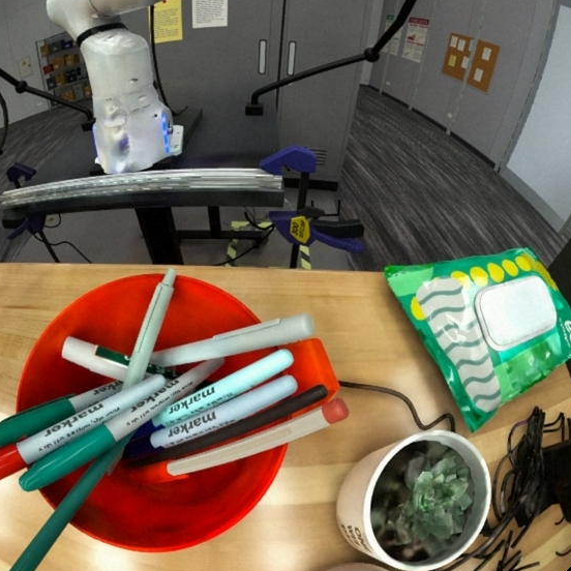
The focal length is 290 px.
The camera depth at the green packet at (509, 304) is 21.7 cm.
The white plant pot at (406, 529) has a depth from the camera of 9.6 cm.
The camera is separated from the dark green writing utensil at (83, 492) by 7.5 cm.
Relative to the camera, the pale grey pen at (269, 338) sits at a depth of 11.9 cm.
For the whitish pen at (276, 438) versus pixel (543, 298), closer to the camera is the whitish pen at (276, 438).
Taking depth into account, the pale grey pen at (269, 338) and the white plant pot at (406, 529) are 12.0 cm apart.
